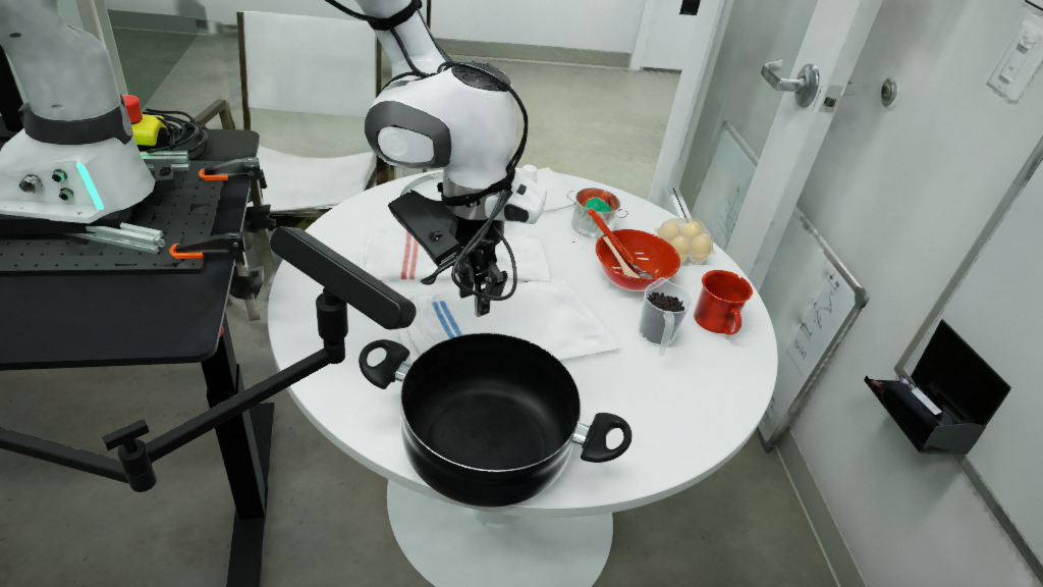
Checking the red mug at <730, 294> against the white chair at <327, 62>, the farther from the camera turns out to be the white chair.
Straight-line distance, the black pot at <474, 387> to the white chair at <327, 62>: 1.52 m.
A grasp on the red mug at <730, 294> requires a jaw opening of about 0.08 m.
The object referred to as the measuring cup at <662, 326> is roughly 0.11 m long.
